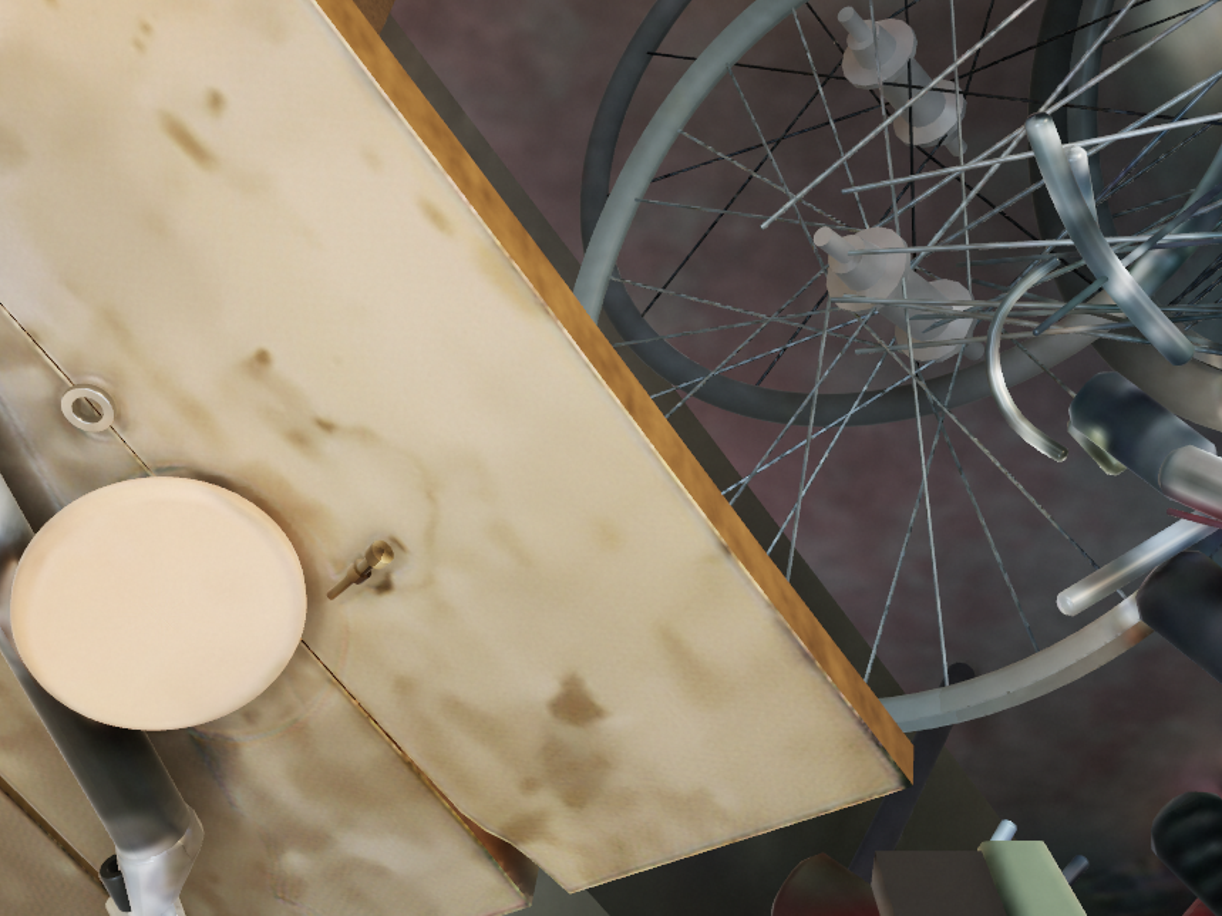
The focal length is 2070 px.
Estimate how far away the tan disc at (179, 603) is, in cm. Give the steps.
Actual span ≈ 8.8 cm
Edge pixels: (10, 603), (305, 603)
Apparent span = 305 - 10 = 295 px
Depth = focal length · actual span / apparent span = 2070 · 8.8 / 295 = 61.7 cm
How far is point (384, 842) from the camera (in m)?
0.71
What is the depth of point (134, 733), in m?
0.67
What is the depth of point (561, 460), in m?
0.59
